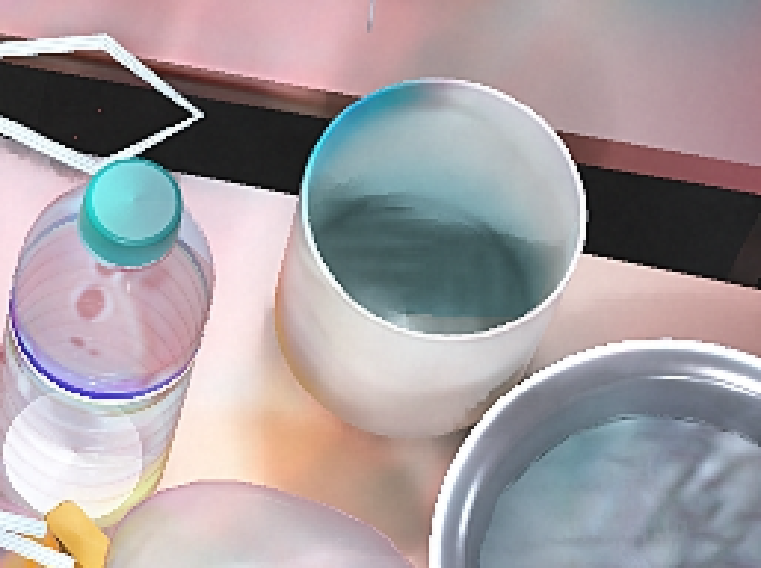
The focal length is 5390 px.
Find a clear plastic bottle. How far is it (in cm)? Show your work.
Pixel: (54, 430)
Edges: (3, 337), (188, 382)
Size in the image = sqrt((188 - 3)^2 + (382 - 337)^2) = 190 px
Actual size: about 6.4 cm
Distance = focal length * actual size / size in the image = 5390 * 6.4 / 190 = 181.6 cm
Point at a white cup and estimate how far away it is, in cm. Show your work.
Pixel: (433, 252)
Edges: (340, 416), (503, 92)
Size in the image = sqrt((503 - 340)^2 + (416 - 92)^2) = 363 px
Actual size: about 13.2 cm
Distance = focal length * actual size / size in the image = 5390 * 13.2 / 363 = 196.0 cm
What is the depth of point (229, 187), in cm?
196.8
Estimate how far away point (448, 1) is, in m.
1.99
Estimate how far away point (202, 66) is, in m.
1.98
